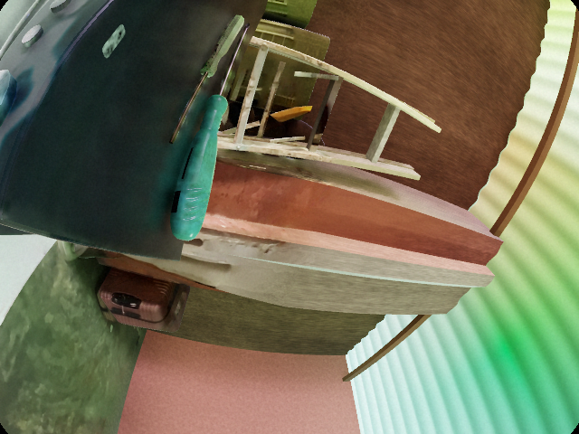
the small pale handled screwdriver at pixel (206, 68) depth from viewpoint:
14 cm
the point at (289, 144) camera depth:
96 cm
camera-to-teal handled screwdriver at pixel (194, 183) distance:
16 cm
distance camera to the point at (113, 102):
6 cm
